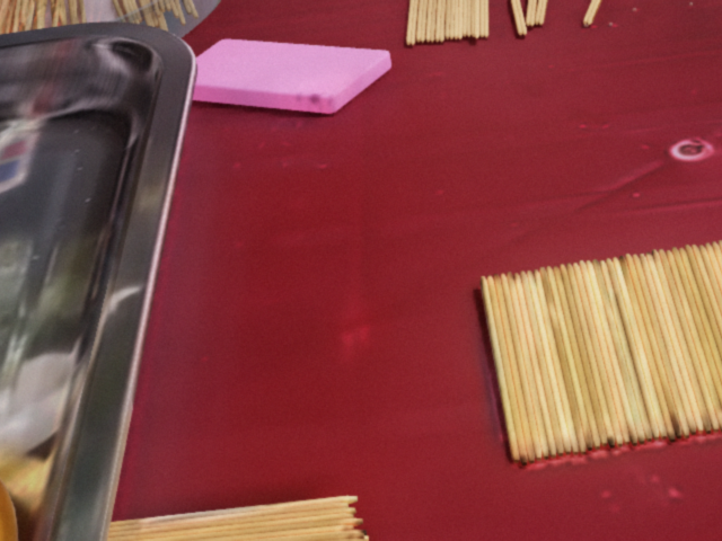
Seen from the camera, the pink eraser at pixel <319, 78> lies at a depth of 0.490 meters.
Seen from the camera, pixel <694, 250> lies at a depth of 0.395 meters.
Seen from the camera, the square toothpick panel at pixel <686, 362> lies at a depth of 0.361 meters.
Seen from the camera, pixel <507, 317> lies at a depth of 0.384 meters.
